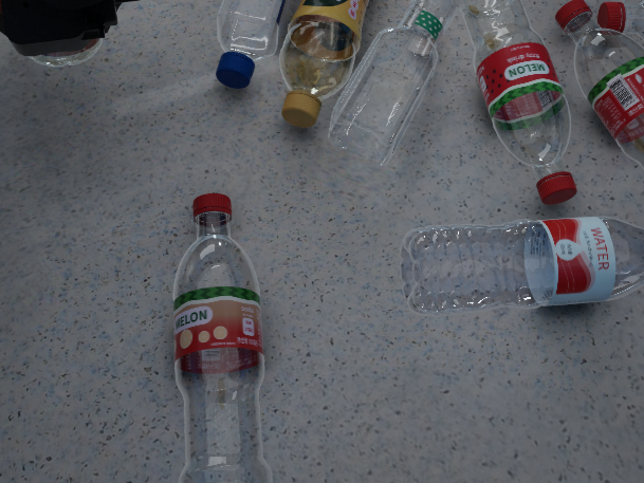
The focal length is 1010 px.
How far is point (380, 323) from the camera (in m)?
0.766
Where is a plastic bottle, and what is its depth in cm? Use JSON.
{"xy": [535, 117], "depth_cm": 79.5}
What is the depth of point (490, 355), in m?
0.762
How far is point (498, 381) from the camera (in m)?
0.753
